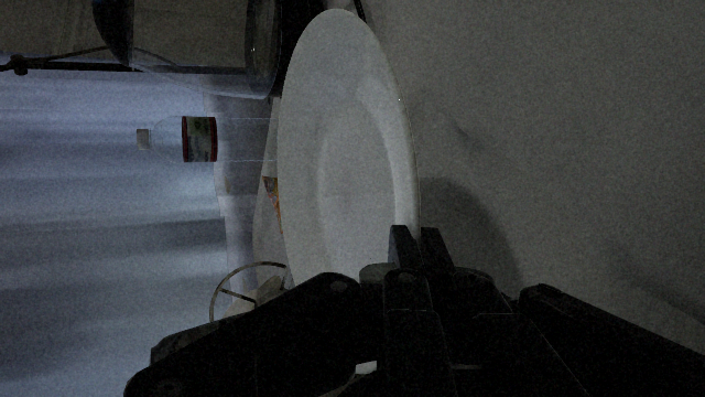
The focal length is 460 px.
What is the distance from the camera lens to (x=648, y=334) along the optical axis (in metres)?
0.104

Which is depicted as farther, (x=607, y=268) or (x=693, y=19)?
(x=607, y=268)

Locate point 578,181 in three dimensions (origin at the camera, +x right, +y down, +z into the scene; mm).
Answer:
(100, -8, 202)

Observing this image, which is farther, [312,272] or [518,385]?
[312,272]

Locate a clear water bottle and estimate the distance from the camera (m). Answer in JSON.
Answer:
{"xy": [260, 136], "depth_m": 0.643}

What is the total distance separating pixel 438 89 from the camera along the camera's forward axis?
29.9 cm

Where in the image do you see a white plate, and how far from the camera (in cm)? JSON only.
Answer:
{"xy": [328, 110], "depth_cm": 25.0}

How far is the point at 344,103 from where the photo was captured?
0.232 metres

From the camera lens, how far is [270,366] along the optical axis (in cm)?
9.6

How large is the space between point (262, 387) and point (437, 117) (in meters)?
0.229

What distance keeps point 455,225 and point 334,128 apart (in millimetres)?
100

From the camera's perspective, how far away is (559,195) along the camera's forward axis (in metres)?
0.212

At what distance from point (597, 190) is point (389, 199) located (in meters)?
0.088

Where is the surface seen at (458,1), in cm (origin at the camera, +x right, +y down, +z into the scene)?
(6.4, -11.8, 27.5)

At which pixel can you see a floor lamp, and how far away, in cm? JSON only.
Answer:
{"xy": [17, 62], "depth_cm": 102.0}

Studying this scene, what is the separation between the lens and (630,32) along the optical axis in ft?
0.581

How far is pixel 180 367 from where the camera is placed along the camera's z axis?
84 millimetres

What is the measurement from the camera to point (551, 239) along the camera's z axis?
0.711 ft

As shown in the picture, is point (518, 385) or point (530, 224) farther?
point (530, 224)

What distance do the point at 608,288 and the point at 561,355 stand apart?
0.275 feet
